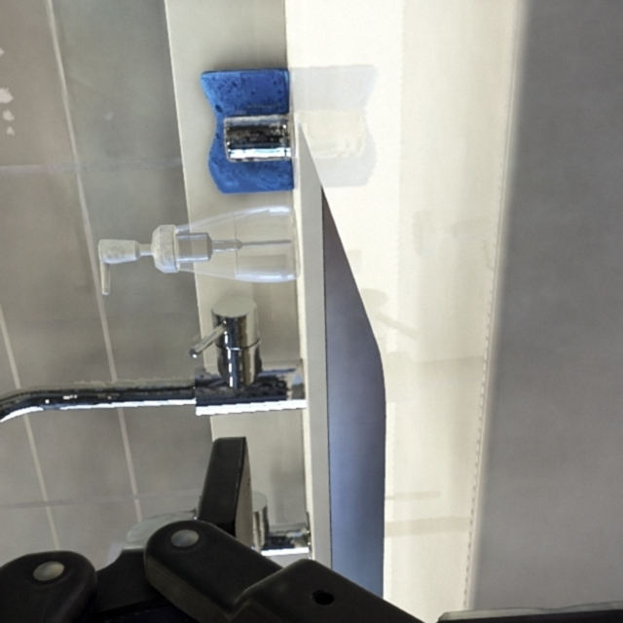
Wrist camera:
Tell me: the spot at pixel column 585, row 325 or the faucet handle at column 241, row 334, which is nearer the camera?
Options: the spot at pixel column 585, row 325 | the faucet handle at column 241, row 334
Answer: the spot at pixel column 585, row 325
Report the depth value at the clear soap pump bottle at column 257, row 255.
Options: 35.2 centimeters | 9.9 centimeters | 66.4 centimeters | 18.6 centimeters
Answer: 66.4 centimeters
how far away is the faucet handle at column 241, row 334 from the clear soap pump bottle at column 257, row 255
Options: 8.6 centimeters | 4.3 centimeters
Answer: 8.6 centimeters
